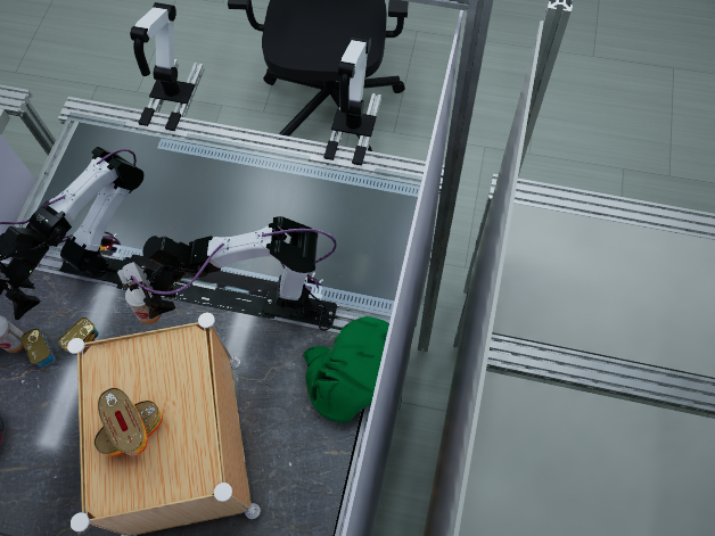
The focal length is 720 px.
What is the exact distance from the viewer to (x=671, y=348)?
6.398ft

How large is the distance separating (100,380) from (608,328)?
1327 mm

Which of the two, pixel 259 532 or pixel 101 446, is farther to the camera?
pixel 259 532

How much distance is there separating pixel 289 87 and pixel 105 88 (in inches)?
33.55

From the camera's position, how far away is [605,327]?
6.505 feet

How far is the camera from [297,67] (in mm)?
2769

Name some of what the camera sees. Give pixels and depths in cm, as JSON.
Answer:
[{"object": "rectangular canned food", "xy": [41, 356], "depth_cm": 193.7}, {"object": "wooden box", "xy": [213, 480], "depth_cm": 152.7}, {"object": "oval canned food", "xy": [109, 402], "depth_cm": 153.0}]

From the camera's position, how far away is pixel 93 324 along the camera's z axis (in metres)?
1.969

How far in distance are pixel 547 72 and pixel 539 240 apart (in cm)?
81.7

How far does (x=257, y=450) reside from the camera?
6.099ft

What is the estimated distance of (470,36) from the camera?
127.2 centimetres

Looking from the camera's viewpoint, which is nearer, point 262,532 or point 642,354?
point 262,532

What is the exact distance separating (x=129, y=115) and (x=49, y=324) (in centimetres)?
73.1

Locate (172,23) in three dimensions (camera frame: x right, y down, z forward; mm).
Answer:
(-565, -747, 2229)

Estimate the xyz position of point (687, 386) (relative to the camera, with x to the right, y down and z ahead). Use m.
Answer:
(0.880, 0.316, 1.901)

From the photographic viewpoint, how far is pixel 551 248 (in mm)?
2093

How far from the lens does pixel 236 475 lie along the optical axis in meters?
1.677

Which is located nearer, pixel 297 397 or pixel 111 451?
pixel 111 451
